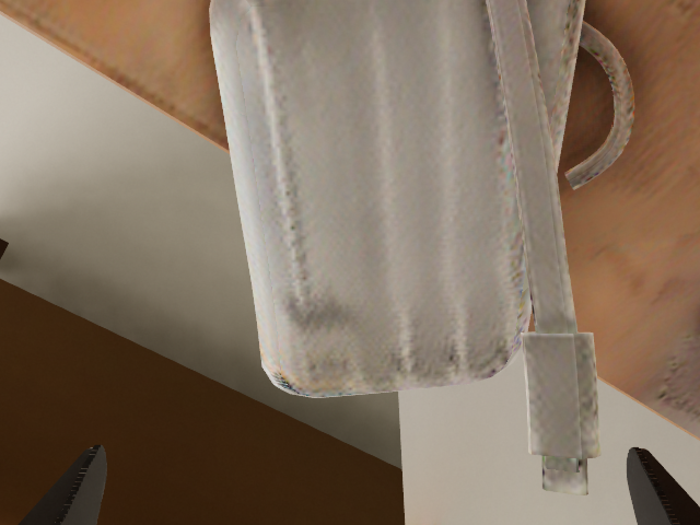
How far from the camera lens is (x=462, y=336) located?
192 millimetres

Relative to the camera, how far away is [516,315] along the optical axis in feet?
0.622

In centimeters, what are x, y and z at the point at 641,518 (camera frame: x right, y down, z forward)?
(4.7, 4.1, 14.6)

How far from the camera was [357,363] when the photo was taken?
0.644 ft

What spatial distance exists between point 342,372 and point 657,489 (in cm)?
7.7

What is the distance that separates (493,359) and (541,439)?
0.253ft

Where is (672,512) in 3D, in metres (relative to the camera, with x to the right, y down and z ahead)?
(0.047, 0.037, 0.134)

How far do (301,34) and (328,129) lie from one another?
1.8 centimetres

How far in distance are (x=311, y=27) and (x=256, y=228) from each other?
0.139 feet

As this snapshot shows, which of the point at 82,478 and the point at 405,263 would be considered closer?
the point at 82,478

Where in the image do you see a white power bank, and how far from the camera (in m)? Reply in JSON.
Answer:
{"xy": [394, 232], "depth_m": 0.176}

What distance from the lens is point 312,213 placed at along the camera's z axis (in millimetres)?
173

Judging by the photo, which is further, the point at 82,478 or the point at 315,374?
the point at 315,374

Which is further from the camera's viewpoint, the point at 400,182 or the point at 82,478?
the point at 400,182

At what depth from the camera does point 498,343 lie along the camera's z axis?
19.4 centimetres

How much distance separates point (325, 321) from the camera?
18.9cm

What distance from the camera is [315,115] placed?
16.1 cm

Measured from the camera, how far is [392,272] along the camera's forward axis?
182 mm
